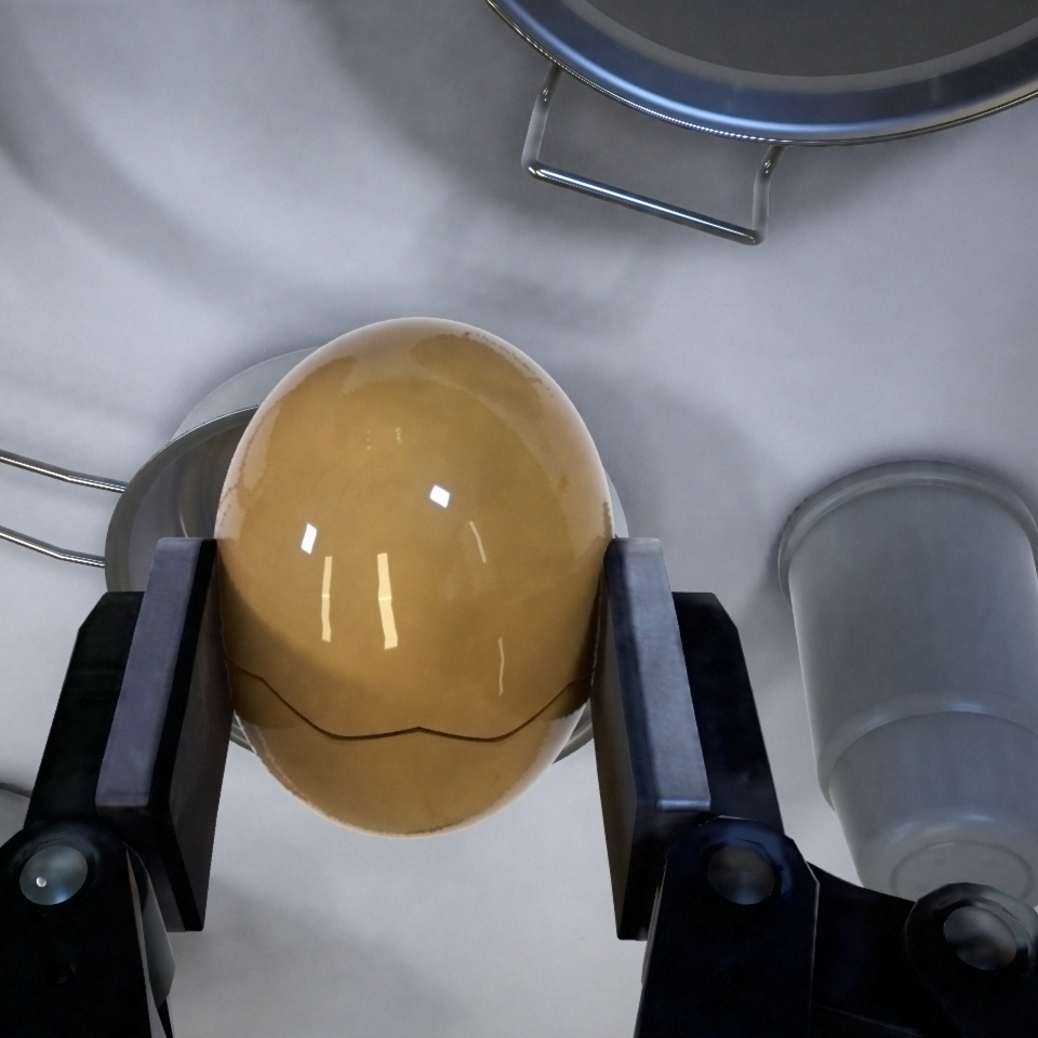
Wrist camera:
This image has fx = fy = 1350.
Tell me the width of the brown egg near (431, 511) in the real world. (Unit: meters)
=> approx. 0.041 meters
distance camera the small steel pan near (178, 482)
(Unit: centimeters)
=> approx. 26.2 centimeters
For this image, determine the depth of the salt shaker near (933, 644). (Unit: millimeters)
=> approx. 207 millimeters
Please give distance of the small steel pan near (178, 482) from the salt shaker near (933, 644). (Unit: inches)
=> approx. 5.5 inches
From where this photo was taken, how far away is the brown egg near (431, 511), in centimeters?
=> approx. 12.6 centimeters
